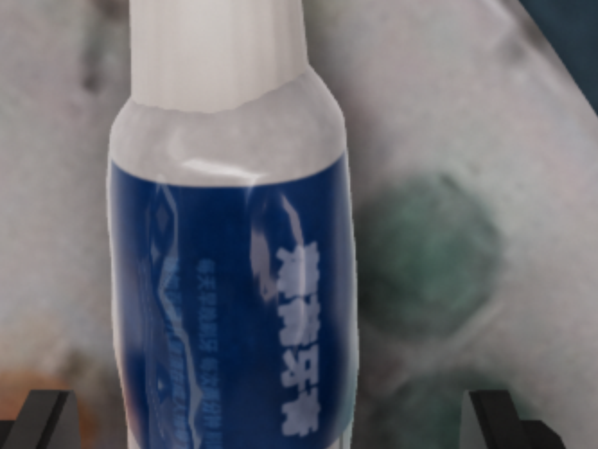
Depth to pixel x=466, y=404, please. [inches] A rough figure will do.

7 inches

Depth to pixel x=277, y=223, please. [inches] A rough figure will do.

6 inches

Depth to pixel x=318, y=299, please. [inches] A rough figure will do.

6 inches

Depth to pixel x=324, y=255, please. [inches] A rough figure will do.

6 inches

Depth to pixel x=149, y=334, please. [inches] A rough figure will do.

6 inches

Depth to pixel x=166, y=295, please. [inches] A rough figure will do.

6 inches

